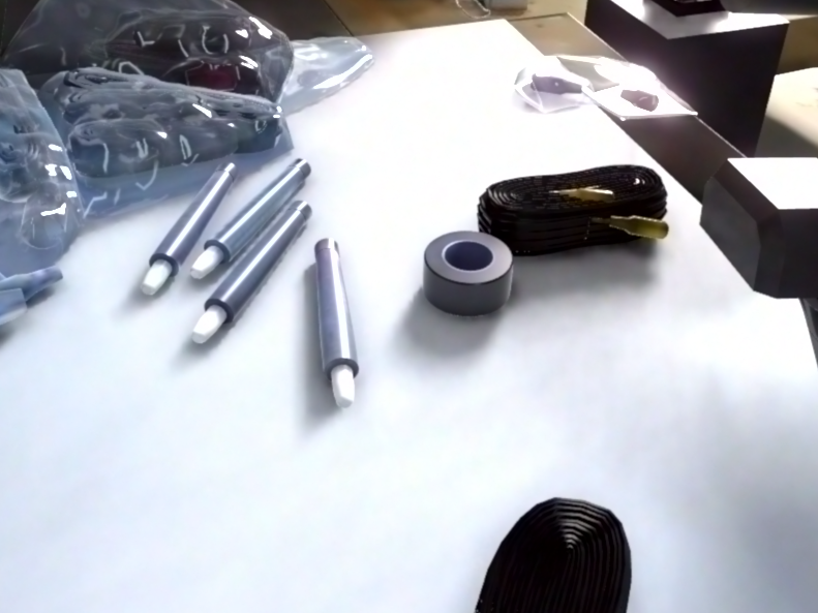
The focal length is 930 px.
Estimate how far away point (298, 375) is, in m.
0.451
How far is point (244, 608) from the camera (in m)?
0.348
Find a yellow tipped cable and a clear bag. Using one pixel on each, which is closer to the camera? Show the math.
Yellow tipped cable: at (616, 188), depth ≈ 55.0 cm
Clear bag: at (609, 80), depth ≈ 74.6 cm
Comparison: 55.0 < 74.6
Closer: yellow tipped cable
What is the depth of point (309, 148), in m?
0.631
